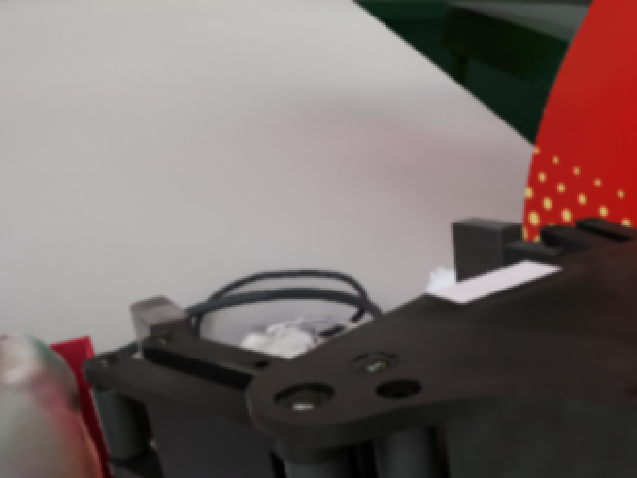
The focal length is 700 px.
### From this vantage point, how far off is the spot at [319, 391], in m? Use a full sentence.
From the viewpoint of this photo, the spot at [319, 391] is 0.072m away.

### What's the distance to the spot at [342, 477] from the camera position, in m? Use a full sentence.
The camera is separated from the spot at [342, 477] by 0.070m.

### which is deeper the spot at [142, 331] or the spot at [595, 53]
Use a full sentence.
When the spot at [142, 331] and the spot at [595, 53] are compared by camera distance, the farther is the spot at [595, 53].

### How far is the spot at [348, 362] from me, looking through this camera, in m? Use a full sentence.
The spot at [348, 362] appears at a camera distance of 0.077m.

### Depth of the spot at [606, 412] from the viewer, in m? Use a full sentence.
From the viewpoint of this photo, the spot at [606, 412] is 0.057m away.

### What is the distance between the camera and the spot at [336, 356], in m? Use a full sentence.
From where the picture was taken, the spot at [336, 356] is about 0.080m away.

